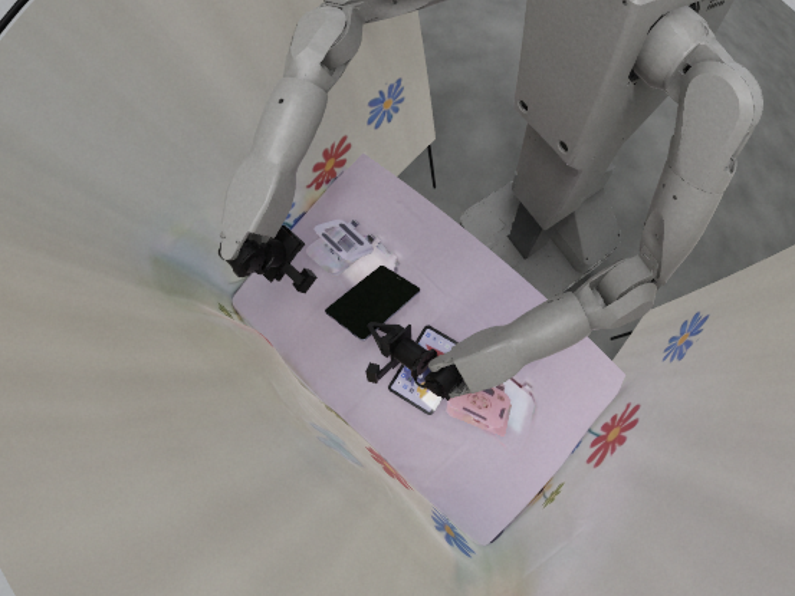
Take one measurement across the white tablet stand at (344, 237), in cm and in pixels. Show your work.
Actual span ~ 16.5 cm
Opposite edges: (320, 265), (358, 222)
Span in the image = sqrt((358 - 320)**2 + (265 - 222)**2) = 57 px
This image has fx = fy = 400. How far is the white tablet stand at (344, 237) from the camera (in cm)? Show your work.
Distance from the camera = focal length * actual span / span in the image = 400 * 16.5 / 57 = 115.8 cm
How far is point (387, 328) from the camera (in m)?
0.907
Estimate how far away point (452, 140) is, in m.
1.909
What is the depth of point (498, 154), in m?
1.848
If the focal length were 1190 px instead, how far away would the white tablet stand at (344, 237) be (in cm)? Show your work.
Distance from the camera = focal length * actual span / span in the image = 1190 * 16.5 / 57 = 344.5 cm
